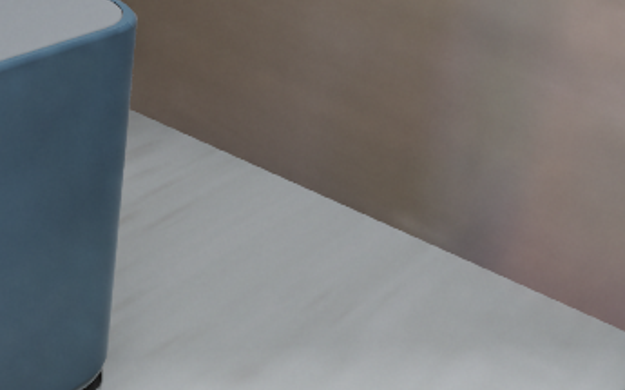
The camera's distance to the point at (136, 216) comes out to 32.1 centimetres.
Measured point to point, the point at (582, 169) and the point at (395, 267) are 6.1 centimetres apart.
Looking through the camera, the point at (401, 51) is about 31.1 centimetres away.
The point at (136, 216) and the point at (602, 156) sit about 13.6 centimetres from each other.
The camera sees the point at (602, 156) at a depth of 28.5 centimetres.
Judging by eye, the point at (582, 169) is 28.9 centimetres from the camera.
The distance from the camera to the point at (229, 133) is 36.1 centimetres.
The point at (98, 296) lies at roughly 23.1 centimetres from the camera.
